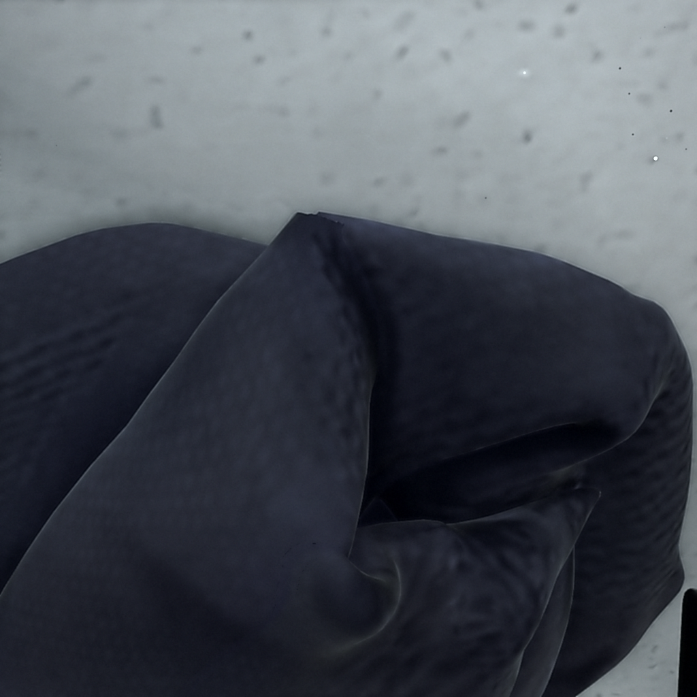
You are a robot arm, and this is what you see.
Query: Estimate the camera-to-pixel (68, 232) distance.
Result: 174 mm
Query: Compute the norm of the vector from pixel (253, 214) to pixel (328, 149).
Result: 21 mm
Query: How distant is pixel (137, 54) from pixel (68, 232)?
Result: 41 mm
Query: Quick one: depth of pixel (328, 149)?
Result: 167 mm
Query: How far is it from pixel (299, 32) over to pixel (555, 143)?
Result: 57 mm
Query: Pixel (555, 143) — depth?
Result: 167 mm
